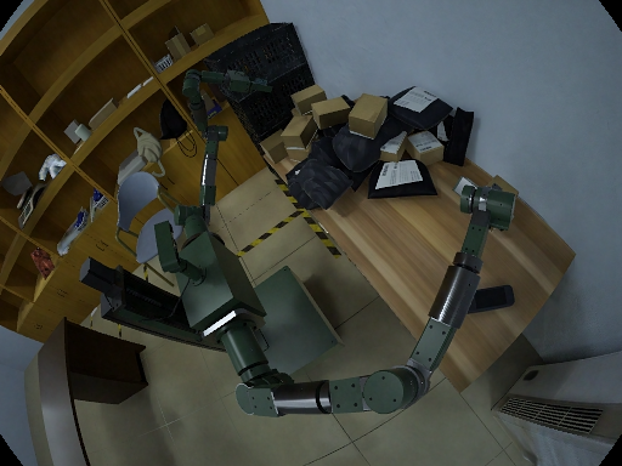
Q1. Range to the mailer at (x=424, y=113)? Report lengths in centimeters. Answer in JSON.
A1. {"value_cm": 70.6}

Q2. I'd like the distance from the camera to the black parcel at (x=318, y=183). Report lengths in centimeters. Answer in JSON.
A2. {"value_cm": 79.2}

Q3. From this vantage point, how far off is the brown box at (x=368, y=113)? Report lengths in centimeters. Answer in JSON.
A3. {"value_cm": 72.5}

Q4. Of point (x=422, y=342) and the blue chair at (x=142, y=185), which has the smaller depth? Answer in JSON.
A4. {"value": "point (x=422, y=342)"}

